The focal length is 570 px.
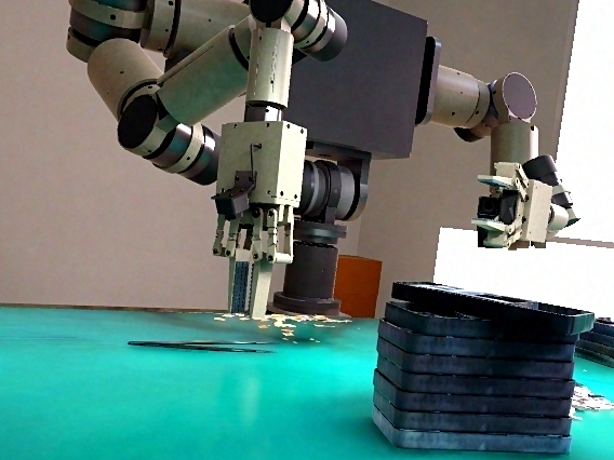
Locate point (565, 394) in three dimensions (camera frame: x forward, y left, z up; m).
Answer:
(0.382, -0.176, -0.112)

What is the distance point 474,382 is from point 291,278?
0.749 m

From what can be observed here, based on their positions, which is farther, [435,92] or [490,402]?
[435,92]

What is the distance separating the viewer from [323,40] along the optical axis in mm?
646

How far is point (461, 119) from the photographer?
124.1 centimetres

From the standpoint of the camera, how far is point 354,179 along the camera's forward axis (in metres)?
1.123

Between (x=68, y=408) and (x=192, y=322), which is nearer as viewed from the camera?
(x=68, y=408)

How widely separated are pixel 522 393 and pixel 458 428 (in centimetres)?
5.0

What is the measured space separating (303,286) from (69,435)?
77.5 cm

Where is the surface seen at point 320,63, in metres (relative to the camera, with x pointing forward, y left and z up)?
(1.015, -0.024, 0.292)

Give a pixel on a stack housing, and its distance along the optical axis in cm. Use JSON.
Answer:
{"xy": [591, 337], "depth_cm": 72.7}

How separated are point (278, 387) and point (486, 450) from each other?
170mm

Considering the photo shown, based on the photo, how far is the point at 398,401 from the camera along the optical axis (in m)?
0.358

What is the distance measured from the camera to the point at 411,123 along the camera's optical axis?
111.7 centimetres

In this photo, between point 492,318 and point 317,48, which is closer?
point 492,318

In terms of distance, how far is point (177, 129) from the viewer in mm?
744

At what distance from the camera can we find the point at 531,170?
3.085 feet

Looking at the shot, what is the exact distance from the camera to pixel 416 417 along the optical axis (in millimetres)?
357

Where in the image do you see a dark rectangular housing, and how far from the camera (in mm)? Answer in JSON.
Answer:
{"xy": [443, 294], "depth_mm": 389}
